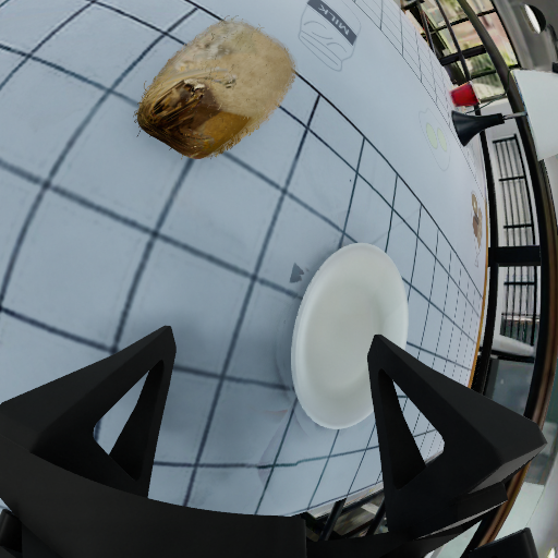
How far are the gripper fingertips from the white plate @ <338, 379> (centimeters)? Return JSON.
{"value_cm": 13.9}
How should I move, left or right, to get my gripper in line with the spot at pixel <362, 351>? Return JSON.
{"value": "right"}
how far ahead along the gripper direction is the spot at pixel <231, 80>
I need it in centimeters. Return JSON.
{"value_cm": 7.3}
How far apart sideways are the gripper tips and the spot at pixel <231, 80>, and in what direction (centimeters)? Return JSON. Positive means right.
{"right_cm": -2.3}
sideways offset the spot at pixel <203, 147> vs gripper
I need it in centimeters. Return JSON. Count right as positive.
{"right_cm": -3.8}
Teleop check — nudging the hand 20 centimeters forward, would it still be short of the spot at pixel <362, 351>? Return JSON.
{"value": false}
